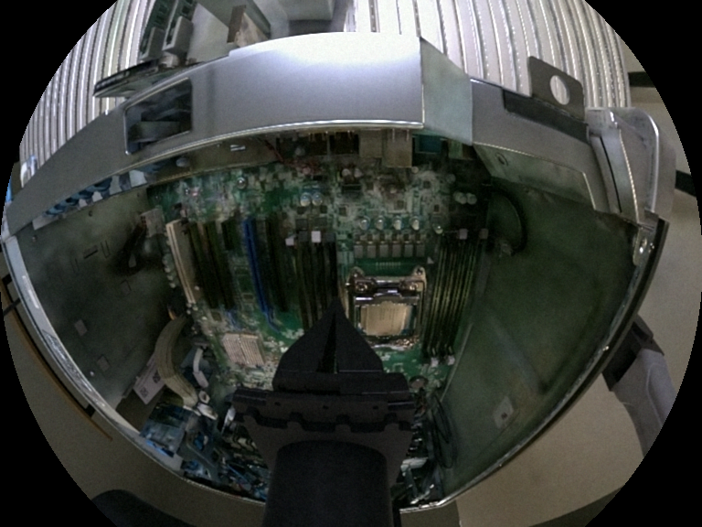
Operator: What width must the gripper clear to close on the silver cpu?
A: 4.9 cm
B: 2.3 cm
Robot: A
